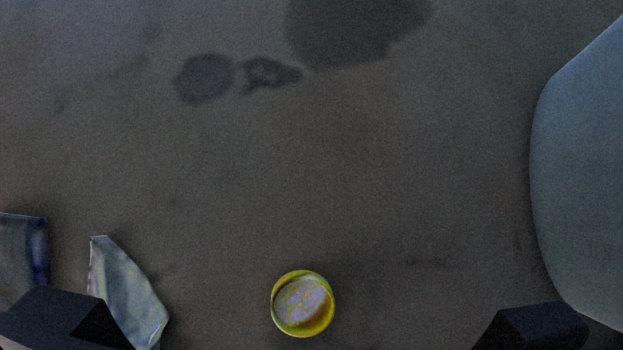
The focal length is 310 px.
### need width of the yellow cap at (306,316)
36 mm

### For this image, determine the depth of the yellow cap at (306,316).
183 mm

